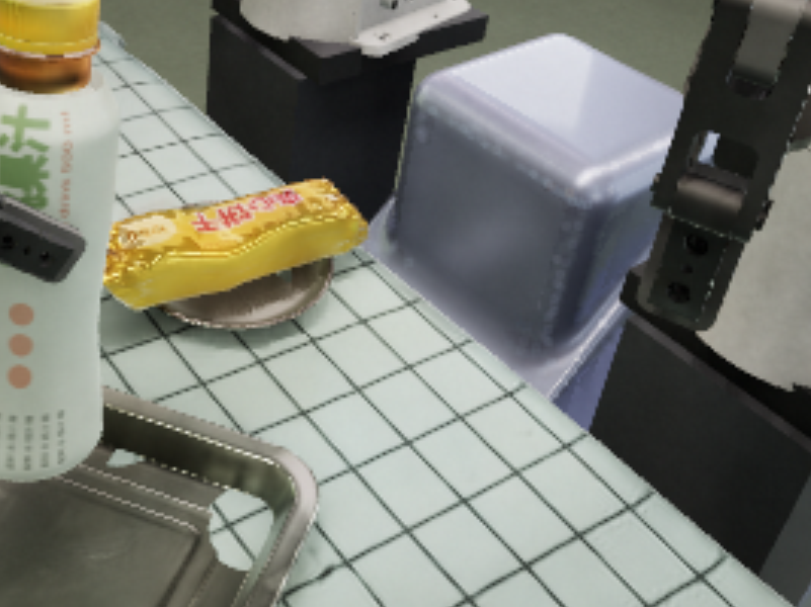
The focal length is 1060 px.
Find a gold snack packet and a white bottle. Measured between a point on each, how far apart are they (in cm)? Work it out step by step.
Gold snack packet: pixel (229, 256), depth ≈ 61.2 cm
White bottle: pixel (25, 329), depth ≈ 42.0 cm
Difference in the image plane ≈ 6.0 cm
Depth difference = 61.2 − 42.0 = 19.2 cm
Straight-line distance = √(difference in the image plane² + depth difference²) = √(6.0² + 19.2²) = 20.1 cm
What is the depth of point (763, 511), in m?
0.648
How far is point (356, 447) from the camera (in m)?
0.569
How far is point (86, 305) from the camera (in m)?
0.432
